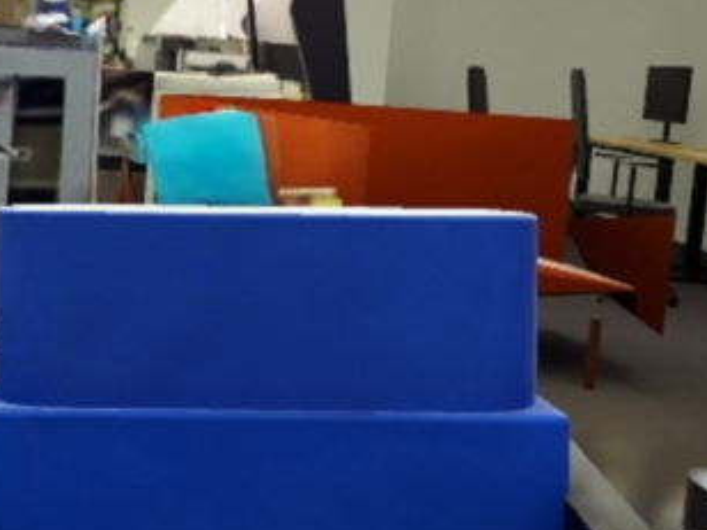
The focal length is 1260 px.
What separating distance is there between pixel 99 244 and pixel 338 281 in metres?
0.025

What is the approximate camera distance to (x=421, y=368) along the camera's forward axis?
13.3 cm

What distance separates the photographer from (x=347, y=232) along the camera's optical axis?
132 mm

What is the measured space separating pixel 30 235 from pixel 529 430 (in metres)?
0.055

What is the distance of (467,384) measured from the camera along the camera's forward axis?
0.439 ft

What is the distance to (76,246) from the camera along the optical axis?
12.9 centimetres

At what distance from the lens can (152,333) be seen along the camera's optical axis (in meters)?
0.130

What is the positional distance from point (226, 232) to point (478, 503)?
0.038 meters

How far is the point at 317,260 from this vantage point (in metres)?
0.131

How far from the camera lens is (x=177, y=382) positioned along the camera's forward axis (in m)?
0.131

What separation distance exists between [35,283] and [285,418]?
0.096ft

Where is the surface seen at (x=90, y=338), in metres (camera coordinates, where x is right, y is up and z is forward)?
(-0.027, -0.008, 0.130)

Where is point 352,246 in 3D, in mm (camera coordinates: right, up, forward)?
(0, 2, 132)

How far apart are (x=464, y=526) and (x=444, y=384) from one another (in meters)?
0.015

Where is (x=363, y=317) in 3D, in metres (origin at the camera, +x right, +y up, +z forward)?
(0.001, -0.005, 0.132)

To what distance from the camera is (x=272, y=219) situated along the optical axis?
0.131m

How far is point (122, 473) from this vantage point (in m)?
0.129

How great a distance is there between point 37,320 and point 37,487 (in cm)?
1.7
